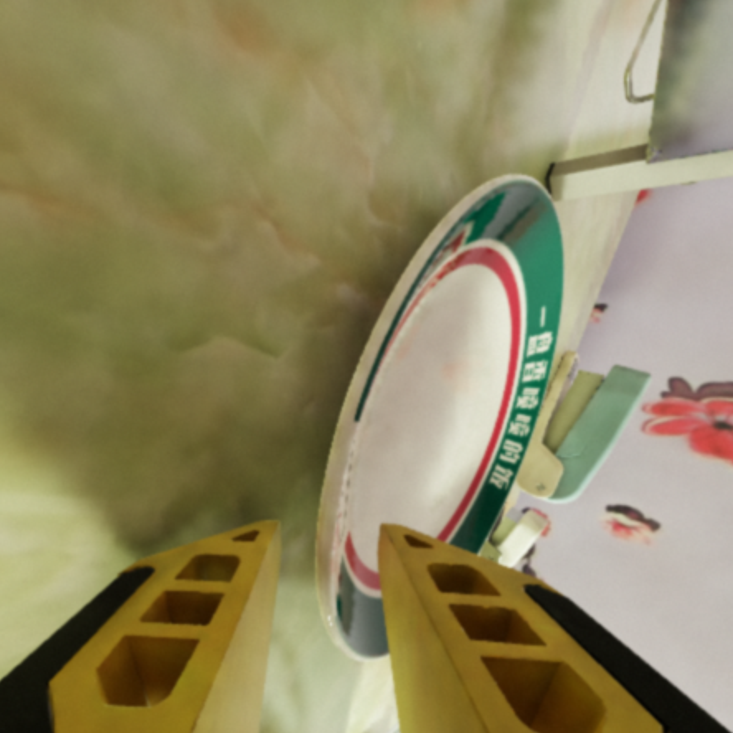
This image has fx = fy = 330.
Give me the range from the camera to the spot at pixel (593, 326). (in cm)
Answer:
About 52.4 cm from the camera.
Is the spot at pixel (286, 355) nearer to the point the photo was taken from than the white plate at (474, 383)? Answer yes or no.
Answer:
Yes
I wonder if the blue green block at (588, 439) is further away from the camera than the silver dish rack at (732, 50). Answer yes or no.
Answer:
Yes
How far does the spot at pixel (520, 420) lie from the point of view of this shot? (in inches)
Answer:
The depth is 9.2 in.
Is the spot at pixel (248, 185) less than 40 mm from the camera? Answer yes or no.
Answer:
No
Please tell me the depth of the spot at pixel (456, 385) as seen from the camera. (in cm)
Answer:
Roughly 17.0 cm.
